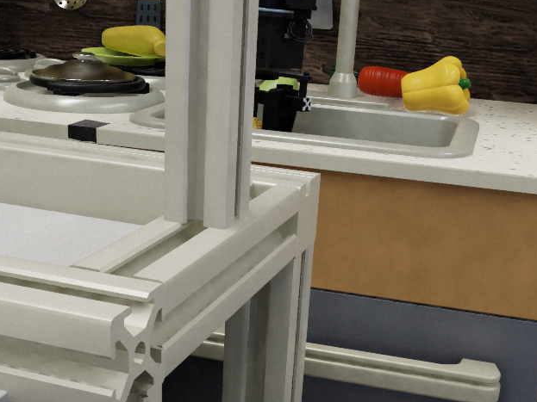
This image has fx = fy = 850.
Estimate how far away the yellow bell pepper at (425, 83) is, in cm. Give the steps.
True size ≈ 6.4 cm
Endpoints: (400, 82), (470, 86)
Size in the image = √((470 − 400)² + (86 − 82)²) = 70 px
Distance = focal length × true size ÷ size in the image = 850 × 6.4 ÷ 70 = 77.7 cm
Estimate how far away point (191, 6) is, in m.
0.341
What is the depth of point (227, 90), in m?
0.342
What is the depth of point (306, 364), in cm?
62.6
